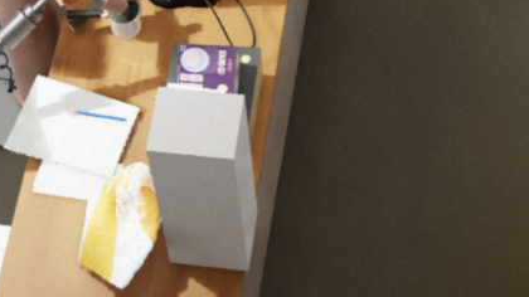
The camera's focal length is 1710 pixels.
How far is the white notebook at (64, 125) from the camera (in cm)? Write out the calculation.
Physical size ≈ 29.7 cm
Opposite edges: (21, 112), (124, 145)
Size in pixels = √((124 − 21)² + (145 − 112)²) = 108 px
Depth = focal length × physical size ÷ size in pixels = 1710 × 29.7 ÷ 108 = 470.2 cm
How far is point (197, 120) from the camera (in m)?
3.848
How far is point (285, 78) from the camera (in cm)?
528.9
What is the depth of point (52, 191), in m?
4.403
